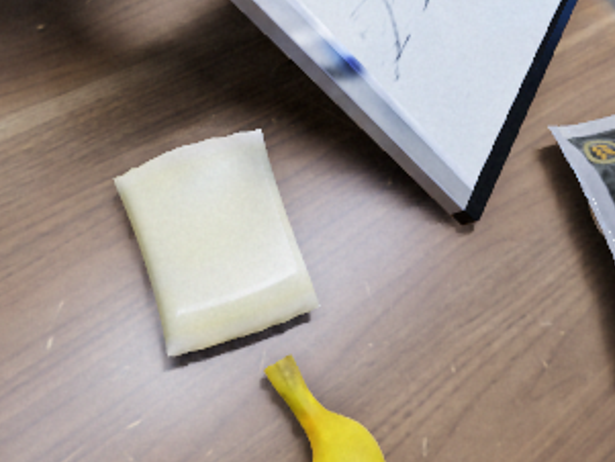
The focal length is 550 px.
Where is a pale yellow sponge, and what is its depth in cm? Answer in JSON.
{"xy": [231, 285], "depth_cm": 25.4}
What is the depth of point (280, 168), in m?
0.301
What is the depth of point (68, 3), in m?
0.310
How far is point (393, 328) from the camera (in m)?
0.283
